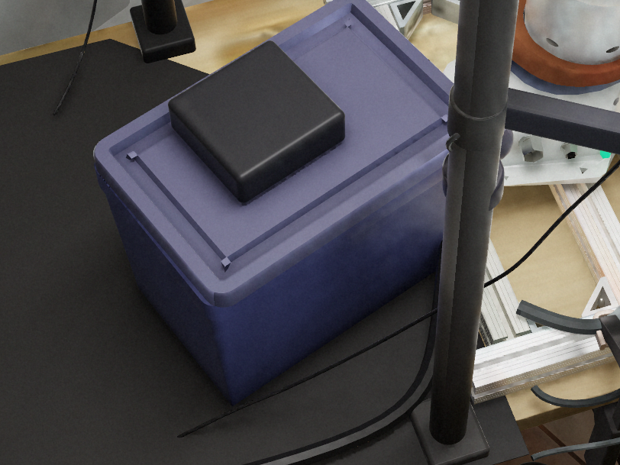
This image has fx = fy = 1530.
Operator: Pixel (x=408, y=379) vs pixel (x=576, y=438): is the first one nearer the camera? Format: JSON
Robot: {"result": true}
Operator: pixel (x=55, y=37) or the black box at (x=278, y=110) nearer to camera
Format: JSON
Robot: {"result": "black box at (x=278, y=110)"}
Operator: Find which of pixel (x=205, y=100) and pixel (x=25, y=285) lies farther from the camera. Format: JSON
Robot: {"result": "pixel (x=25, y=285)"}
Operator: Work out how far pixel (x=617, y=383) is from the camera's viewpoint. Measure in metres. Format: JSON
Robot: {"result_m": 1.47}
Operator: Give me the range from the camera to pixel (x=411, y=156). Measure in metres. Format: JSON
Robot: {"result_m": 1.34}
